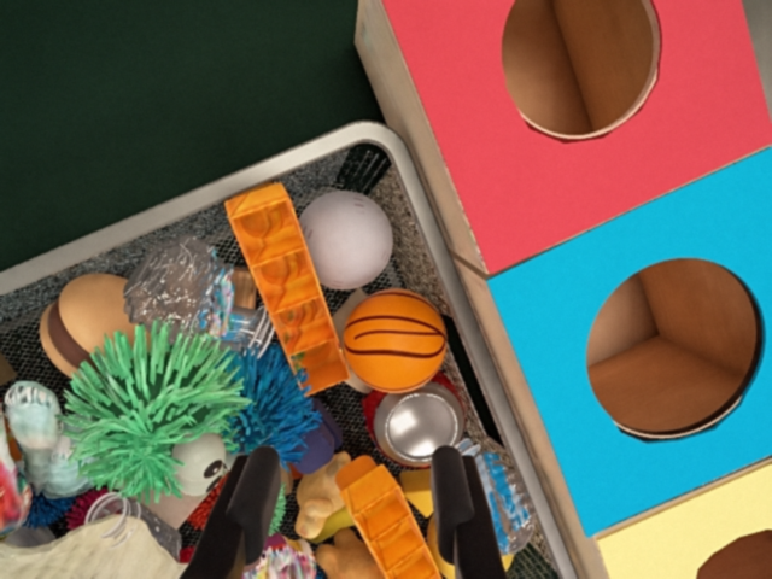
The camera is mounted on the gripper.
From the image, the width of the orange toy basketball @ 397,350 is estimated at 5.8 centimetres.
